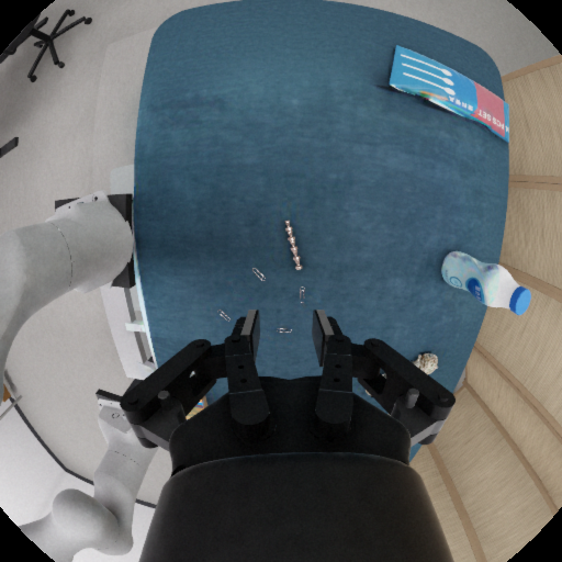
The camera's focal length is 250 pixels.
Question: The white bottle at 467,269 is how far from the camera? Report lengths in mm. Just the number.
Answer: 335

Question: the depth at the point at 284,355? Report lengths in mm. Just the number.
Answer: 459

Question: Tell me the distance from the camera to the point at 338,370. Report lengths in mm. Just the number.
Answer: 93

Question: what depth is the point at 89,160 at
Report lengths in mm. Just the number.
Answer: 978

Question: I want to know how far the point at 62,279 is from the camera. Report lengths in mm. Just the number.
Answer: 230

